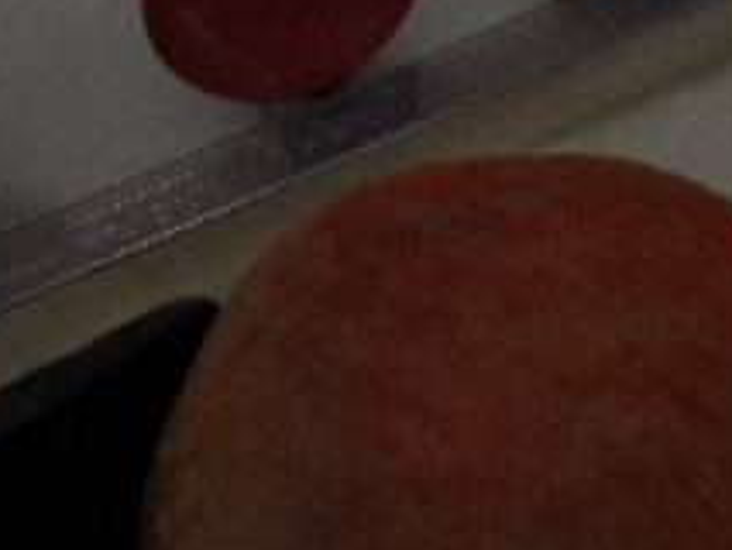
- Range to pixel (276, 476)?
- 3.4 in
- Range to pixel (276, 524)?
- 3.3 in
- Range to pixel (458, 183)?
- 4.2 in
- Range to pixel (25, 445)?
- 3.5 in
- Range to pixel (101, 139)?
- 10.4 in
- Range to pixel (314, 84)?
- 9.9 in
